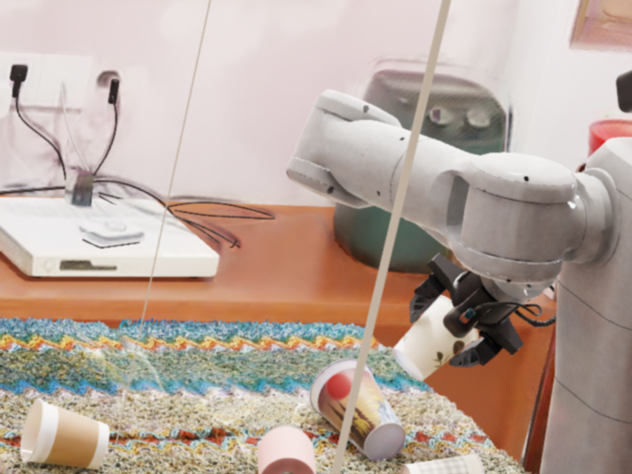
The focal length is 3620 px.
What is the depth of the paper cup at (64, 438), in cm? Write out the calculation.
True size ≈ 6.3 cm
Opposite edges: (62, 465), (67, 410)
Apparent size = √((67 - 62)² + (465 - 410)²) = 55 px
Distance = focal length × true size / apparent size = 3620 × 6.3 / 55 = 414.7 cm
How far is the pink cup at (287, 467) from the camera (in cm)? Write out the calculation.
True size ≈ 6.5 cm
Opposite edges: (258, 469), (315, 466)
Apparent size = √((315 - 258)² + (469 - 466)²) = 57 px
Distance = focal length × true size / apparent size = 3620 × 6.5 / 57 = 412.8 cm
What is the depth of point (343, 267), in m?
5.937
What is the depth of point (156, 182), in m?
6.034
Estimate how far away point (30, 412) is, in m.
4.162
